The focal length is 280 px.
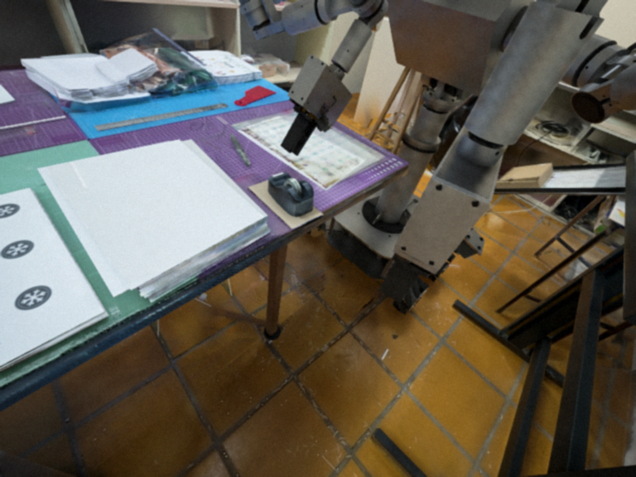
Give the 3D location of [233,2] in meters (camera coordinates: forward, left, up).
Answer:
(1.541, 0.471, 1.308)

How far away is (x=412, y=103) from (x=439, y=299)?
1390 millimetres

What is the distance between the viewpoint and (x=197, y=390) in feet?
3.276

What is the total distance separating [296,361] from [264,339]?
16.1 cm

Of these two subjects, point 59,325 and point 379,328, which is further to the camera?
point 379,328

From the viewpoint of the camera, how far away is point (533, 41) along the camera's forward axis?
0.567 ft

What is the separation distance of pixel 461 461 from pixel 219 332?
1017 mm

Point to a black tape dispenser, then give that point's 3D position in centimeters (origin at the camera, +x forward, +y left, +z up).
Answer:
(288, 191), at (49.7, 5.3, 8.4)

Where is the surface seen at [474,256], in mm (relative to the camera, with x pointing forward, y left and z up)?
(1740, -979, -112)

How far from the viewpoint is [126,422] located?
0.904 m

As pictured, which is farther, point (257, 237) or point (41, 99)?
point (41, 99)

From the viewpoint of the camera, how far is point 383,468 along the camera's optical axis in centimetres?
93.2

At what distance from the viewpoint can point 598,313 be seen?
80.8 centimetres

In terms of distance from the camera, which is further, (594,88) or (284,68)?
(284,68)

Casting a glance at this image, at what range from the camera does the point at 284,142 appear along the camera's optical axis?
60.5 centimetres

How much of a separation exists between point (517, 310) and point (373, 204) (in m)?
0.977

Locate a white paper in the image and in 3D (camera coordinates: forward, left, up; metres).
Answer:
[174,208], at (0.430, 0.223, 0.047)

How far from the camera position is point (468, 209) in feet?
0.659

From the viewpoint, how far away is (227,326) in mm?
1176
